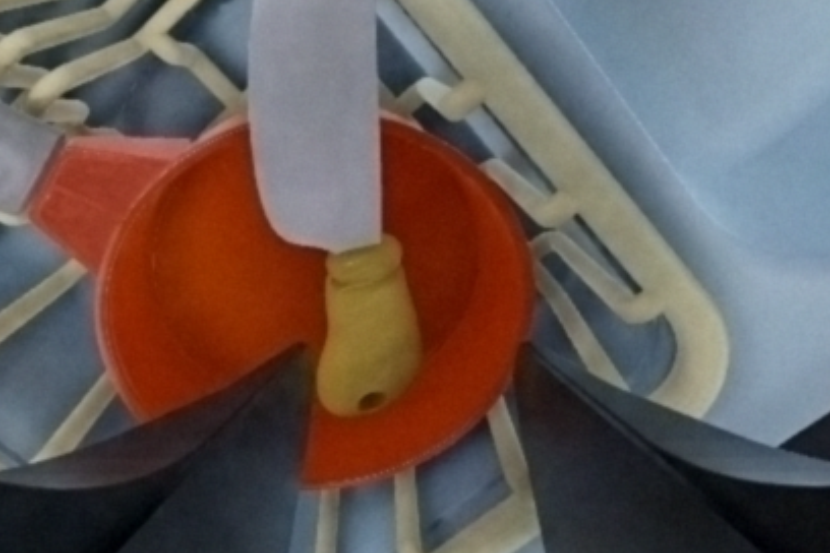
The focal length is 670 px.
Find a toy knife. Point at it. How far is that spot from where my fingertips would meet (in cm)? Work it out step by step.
Where the fingertips would meet: pixel (414, 357), depth ≈ 13.5 cm
Toy knife: pixel (330, 194), depth ≈ 12.4 cm
Forward = object depth − fingertip depth = 12.4 − 13.5 = -1.1 cm
Right of the fingertips ≈ -1.6 cm
Down from the fingertips ≈ -3.1 cm
Distance = √(forward² + right² + down²) = √((-1.1)² + (-1.6)² + (-3.1)²) = 3.7 cm
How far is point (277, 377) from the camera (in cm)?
10.2
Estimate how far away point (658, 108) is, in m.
0.172
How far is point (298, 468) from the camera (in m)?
0.119
